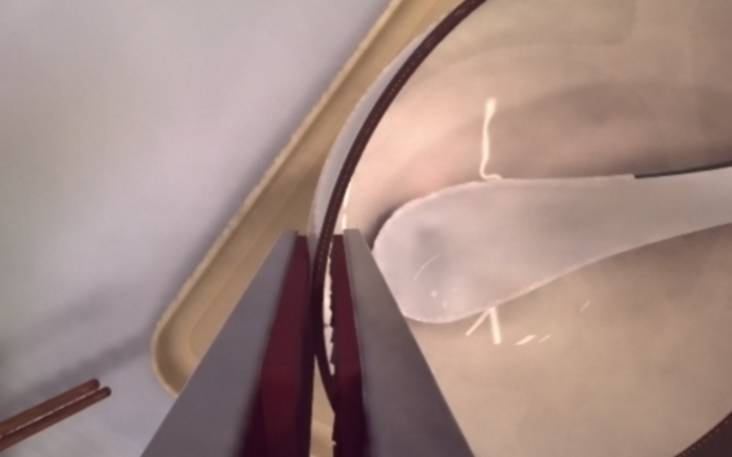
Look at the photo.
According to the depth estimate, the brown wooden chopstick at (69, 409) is thirteen centimetres from the camera.
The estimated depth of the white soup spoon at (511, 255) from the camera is eleven centimetres.
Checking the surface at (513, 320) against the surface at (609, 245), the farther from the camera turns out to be the surface at (513, 320).
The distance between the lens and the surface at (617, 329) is twelve centimetres.
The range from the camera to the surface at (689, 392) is ten centimetres.
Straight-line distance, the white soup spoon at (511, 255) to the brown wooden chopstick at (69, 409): eighteen centimetres.
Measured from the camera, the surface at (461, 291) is twelve centimetres away.
